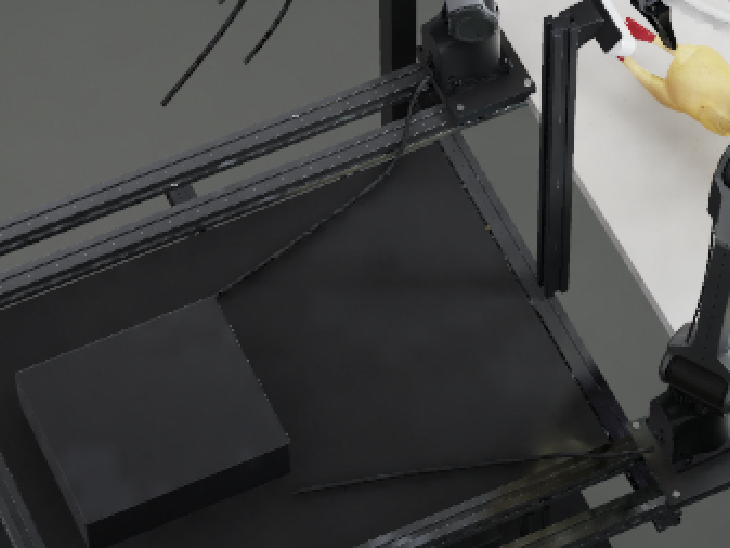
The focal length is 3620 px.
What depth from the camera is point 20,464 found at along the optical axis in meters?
4.322

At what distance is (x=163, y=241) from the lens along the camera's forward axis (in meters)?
4.492

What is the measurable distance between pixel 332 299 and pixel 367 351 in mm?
87

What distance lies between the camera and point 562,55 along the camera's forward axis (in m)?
4.034

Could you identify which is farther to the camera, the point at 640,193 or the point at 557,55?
the point at 640,193

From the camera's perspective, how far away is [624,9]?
4.640 meters

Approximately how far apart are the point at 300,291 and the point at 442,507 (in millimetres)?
354

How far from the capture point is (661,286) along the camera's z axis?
4.413 m

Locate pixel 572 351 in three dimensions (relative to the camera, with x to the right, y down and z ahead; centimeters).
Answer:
(25.3, 9.5, 440.4)

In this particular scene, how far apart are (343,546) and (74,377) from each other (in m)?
0.380

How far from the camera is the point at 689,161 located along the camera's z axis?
177.63 inches

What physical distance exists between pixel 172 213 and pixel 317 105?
242mm

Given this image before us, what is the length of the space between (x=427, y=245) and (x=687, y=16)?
472 mm

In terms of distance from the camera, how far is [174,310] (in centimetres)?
435.6

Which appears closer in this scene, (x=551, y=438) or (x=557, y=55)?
(x=557, y=55)

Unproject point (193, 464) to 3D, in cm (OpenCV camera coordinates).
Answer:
(-20.0, 22.3, 423.6)

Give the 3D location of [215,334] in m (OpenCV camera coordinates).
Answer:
(-0.179, 0.073, 4.335)

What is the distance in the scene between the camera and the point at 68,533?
14.003 ft

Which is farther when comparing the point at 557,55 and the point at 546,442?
the point at 546,442

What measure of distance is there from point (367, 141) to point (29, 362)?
20.29 inches

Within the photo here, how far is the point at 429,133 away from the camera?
4559 mm
